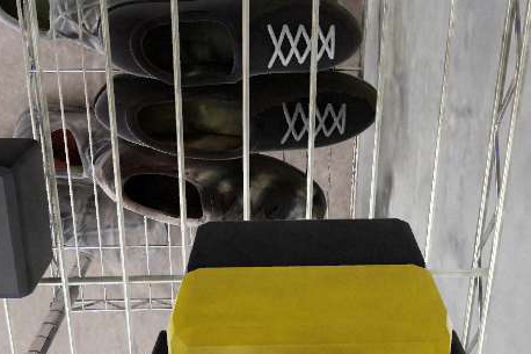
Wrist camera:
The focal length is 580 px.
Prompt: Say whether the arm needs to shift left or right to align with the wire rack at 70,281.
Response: left

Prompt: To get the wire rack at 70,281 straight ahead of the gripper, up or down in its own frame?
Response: down

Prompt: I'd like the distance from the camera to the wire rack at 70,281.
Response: 29.2 centimetres

